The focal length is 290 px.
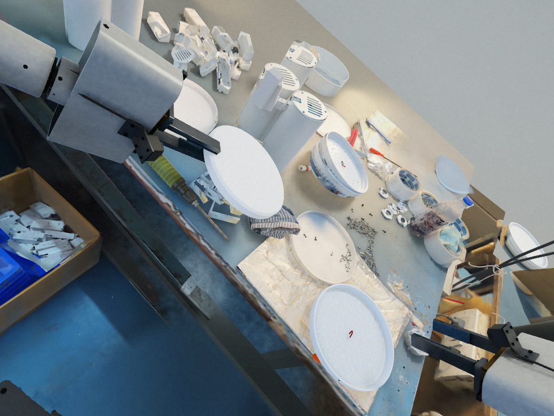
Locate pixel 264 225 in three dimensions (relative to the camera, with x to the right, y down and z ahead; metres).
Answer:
(-0.028, 0.034, 0.550)

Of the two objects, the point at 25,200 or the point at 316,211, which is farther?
the point at 25,200

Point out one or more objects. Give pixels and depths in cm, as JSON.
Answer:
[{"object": "round shallow white tray", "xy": [345, 341], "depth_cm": 52.7}, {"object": "round white cover", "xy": [253, 189], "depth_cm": 44.7}, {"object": "cardboard box", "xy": [56, 241], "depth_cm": 96.7}, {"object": "clear bottle", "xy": [445, 215], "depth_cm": 77.7}]

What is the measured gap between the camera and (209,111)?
0.669 meters

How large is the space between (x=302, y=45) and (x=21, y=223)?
1.133 meters

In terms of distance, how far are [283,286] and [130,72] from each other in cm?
41.8

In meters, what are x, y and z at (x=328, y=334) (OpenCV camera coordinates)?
(0.086, 0.222, 0.516)

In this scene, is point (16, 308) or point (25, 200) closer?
point (16, 308)

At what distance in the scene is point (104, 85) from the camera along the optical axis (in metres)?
0.266

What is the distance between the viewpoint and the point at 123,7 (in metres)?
0.595

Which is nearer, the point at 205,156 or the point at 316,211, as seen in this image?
the point at 205,156

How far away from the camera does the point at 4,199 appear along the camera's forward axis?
89.5 centimetres

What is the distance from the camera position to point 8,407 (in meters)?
0.596

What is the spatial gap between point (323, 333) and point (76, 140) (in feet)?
1.568

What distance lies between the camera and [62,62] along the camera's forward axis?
0.847 ft

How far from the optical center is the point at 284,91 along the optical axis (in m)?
0.561

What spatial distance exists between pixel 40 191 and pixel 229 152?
93.4 cm

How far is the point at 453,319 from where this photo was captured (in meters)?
0.873
